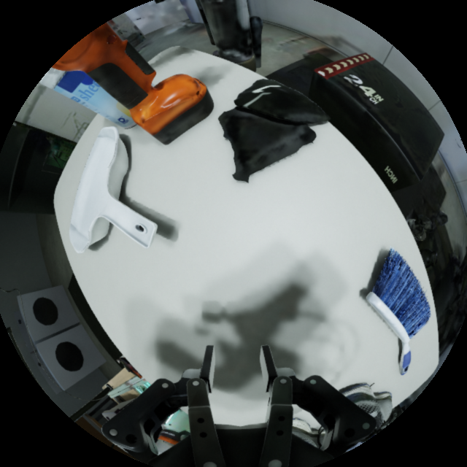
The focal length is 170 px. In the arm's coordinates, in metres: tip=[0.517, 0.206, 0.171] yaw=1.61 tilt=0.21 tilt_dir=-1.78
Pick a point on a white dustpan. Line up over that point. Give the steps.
White dustpan: at (101, 187)
Spot straight below the gripper: (249, 308)
Offset right in the picture ≈ -0.290 m
Offset up in the picture ≈ 0.190 m
Picture right, in the arm's axes = (cos(yaw), sin(yaw)) = (cos(1.61), sin(1.61)) = (-0.039, 0.999)
Picture up, in the arm's axes = (-sin(yaw), cos(yaw)) = (-0.999, -0.039)
Move = offset right * picture right + offset up * picture up = -0.290 * (-0.039, 0.999) + 0.190 * (-0.999, -0.039) = (-0.179, -0.297) m
New position = tip + move = (0.517, 0.206) + (-0.179, -0.297) = (0.338, -0.091) m
Length of the move = sqrt((-0.179)^2 + (-0.297)^2) = 0.347 m
Lined up before the move (within 0.02 m)? 0.347 >= 0.02, so no
